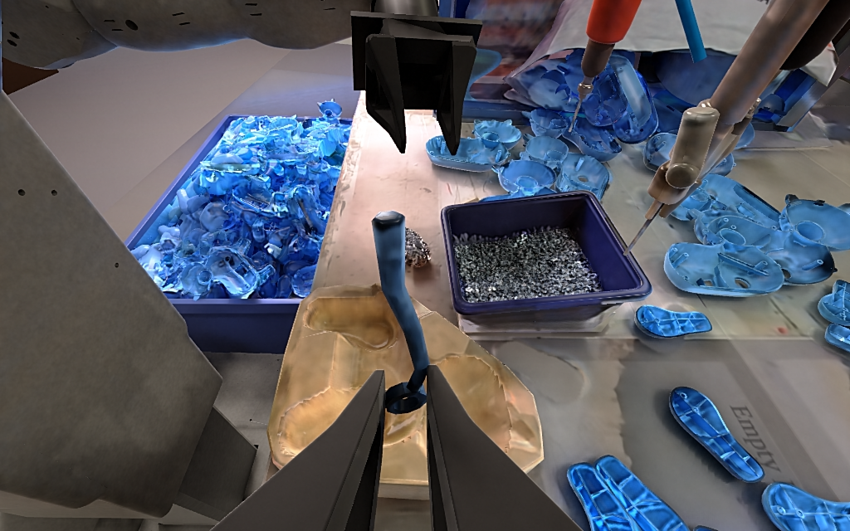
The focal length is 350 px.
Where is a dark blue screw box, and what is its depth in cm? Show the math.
Pixel: (525, 211)
Endpoints: (539, 195), (555, 330)
Apparent size = sqrt((555 - 539)^2 + (330 - 195)^2) = 136 px
True size: about 14.6 cm
Distance = focal length * true size / apparent size = 350 * 14.6 / 136 = 37.6 cm
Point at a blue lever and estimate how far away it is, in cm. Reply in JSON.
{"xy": [392, 233], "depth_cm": 6.9}
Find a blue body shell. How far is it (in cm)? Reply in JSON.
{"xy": [493, 138], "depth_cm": 56.9}
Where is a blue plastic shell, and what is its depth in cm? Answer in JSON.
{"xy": [693, 271], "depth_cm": 40.9}
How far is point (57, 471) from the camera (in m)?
0.263
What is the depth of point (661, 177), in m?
0.143
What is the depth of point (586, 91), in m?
0.314
